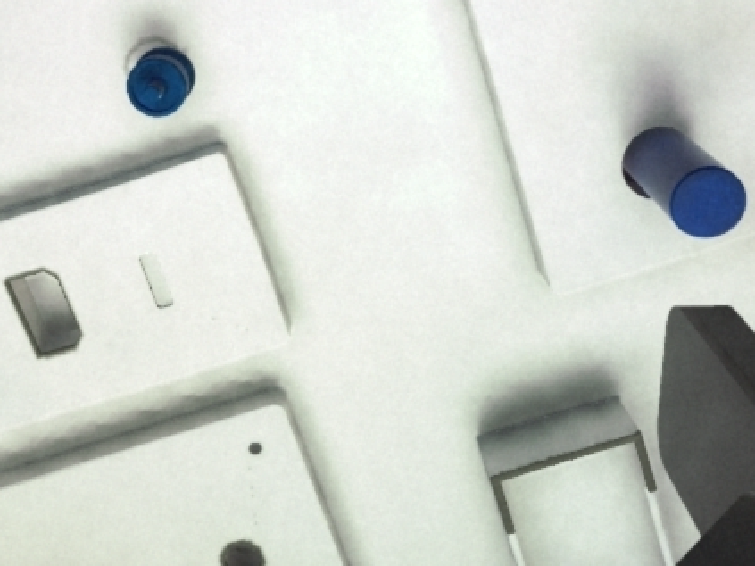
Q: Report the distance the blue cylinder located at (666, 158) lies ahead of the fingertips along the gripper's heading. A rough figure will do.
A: 10 centimetres
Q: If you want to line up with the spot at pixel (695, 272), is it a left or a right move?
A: right
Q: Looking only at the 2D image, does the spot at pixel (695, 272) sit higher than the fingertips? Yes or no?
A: yes
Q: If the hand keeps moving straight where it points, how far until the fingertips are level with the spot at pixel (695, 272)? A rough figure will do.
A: 13 centimetres
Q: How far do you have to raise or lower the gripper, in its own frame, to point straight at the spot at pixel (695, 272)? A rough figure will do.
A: 4 centimetres down
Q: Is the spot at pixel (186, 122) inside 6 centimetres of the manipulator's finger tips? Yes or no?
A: no
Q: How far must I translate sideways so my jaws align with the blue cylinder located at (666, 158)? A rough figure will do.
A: 7 centimetres to the right
